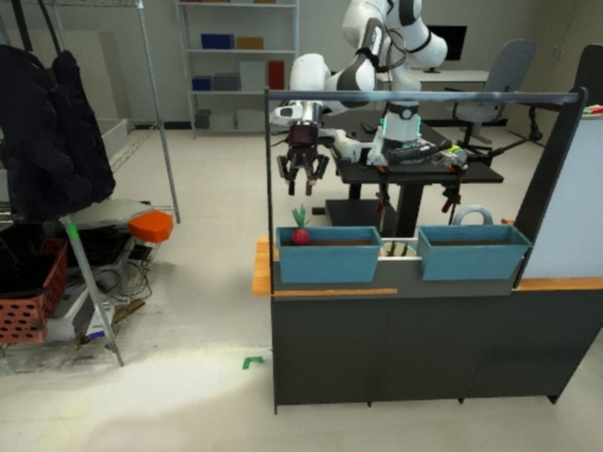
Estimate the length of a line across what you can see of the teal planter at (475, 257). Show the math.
Actual span ≈ 14.2 cm
Opposite edges: (475, 225), (475, 278)
Span in pixels = 278 − 225 = 53 px
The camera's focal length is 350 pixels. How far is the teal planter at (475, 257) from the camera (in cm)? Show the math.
Distance from the camera = focal length × actual span ÷ span in pixels = 350 × 14.2 ÷ 53 = 93.8 cm
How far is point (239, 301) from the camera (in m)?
1.748
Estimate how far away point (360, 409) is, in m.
1.271
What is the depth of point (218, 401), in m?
1.286
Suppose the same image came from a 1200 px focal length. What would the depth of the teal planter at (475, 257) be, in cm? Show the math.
Distance from the camera = focal length × actual span ÷ span in pixels = 1200 × 14.2 ÷ 53 = 321.5 cm
